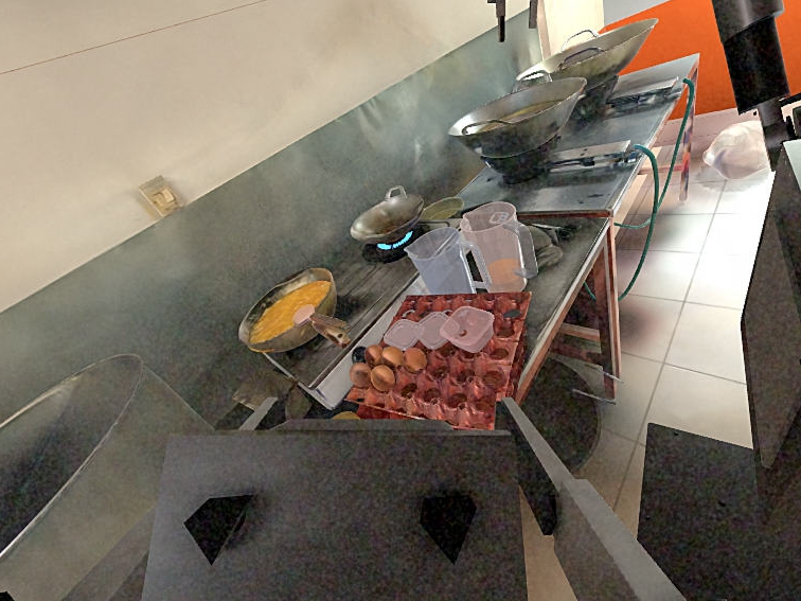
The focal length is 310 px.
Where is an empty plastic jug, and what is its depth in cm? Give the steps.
Position in the image: (447, 270)
Edges: (423, 281), (478, 247)
Span in pixels = sqrt((478 - 423)^2 + (281 - 247)^2) = 65 px
Actual span: about 15.6 cm
Depth = focal length * actual span / span in pixels = 310 * 15.6 / 65 = 74.4 cm
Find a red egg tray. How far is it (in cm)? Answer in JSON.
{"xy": [464, 417], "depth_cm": 46.0}
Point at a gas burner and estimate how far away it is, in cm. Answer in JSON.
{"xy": [604, 155], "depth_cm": 110.1}
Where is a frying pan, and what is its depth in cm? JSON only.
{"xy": [281, 288], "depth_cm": 95.3}
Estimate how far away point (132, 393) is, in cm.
47.4
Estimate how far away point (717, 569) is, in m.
0.647
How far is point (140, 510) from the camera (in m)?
0.425
